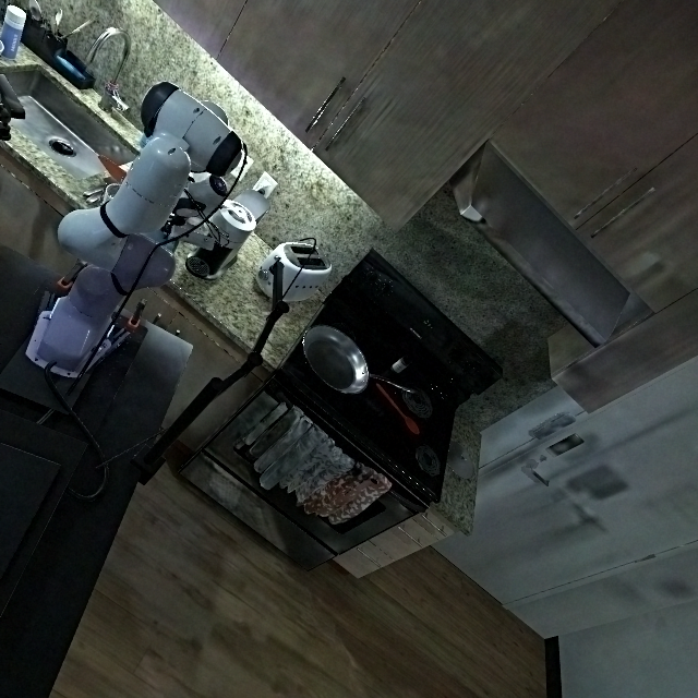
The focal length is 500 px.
> I want to know how far point (x=7, y=312) is from the camera. Answer in feet.
~4.3 feet
> Depth ordering question: the oven drawer near (x=205, y=464) in front of the cupboard door near (x=399, y=106) relative to the camera?
no
> Estimate the distance between the camera and the metal pan near (x=347, y=376). Answer in feet.
~6.4 feet
> From the camera, how far is point (x=292, y=237), in feet?
~7.3 feet
> what is distance of point (x=417, y=235) to the camera
Answer in feet.
~6.7 feet
> Less than 8 feet between the lens and point (x=495, y=21)?
yes
> How far back from the lens is point (x=402, y=323), in feet?
~7.2 feet
> What is the Euclidean distance between point (x=495, y=21) and the oven drawer near (x=205, y=464), in feet?
~6.3 feet
